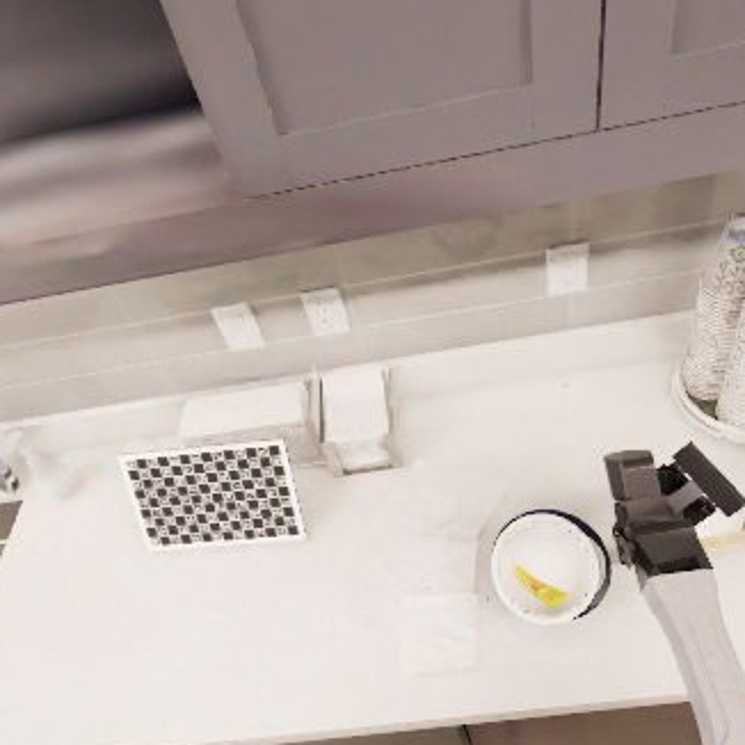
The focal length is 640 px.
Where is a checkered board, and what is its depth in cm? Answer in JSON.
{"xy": [259, 494], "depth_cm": 114.0}
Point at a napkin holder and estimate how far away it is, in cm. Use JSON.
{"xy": [396, 458], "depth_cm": 121.0}
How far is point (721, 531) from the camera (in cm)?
102.4
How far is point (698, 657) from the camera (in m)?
0.62
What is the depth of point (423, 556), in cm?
109.4
